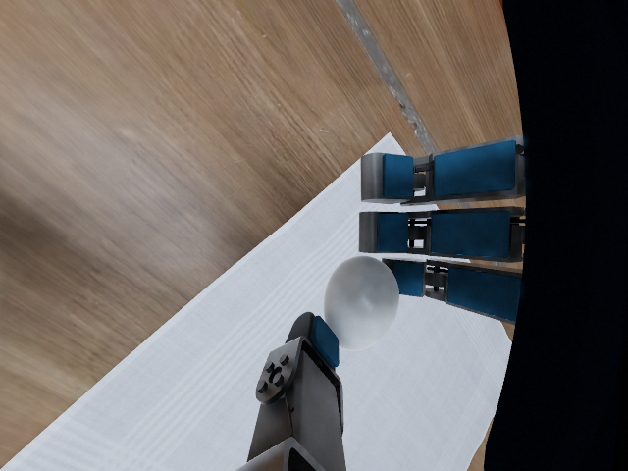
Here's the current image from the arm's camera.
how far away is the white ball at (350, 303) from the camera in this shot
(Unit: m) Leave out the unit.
0.104
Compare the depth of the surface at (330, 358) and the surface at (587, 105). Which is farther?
surface at (330, 358)
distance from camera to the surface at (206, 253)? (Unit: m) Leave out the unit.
0.137
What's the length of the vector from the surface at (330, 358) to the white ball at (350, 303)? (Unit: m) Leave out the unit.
0.028
